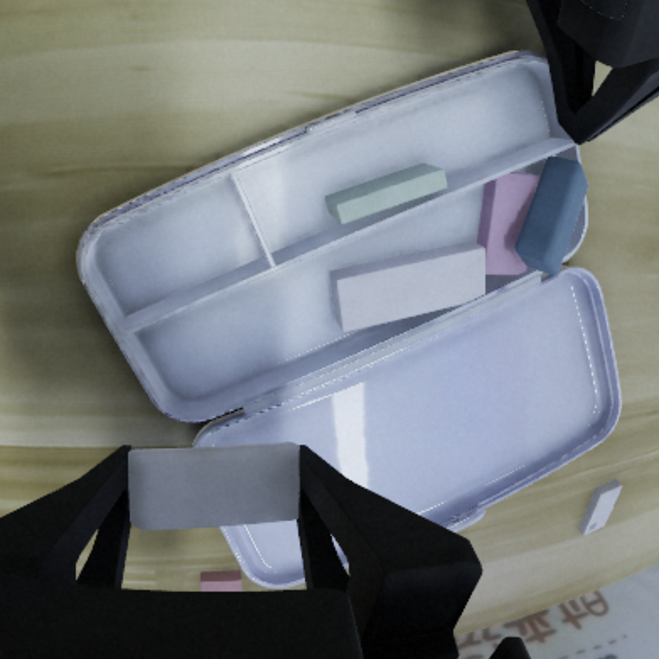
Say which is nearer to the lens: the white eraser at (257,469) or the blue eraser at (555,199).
the white eraser
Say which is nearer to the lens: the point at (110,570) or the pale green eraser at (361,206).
the point at (110,570)
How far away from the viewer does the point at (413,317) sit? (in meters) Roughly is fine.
0.20 meters
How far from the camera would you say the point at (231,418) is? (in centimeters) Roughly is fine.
20 centimeters
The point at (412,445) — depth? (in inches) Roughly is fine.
9 inches
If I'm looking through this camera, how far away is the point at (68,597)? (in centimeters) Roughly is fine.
6 centimeters
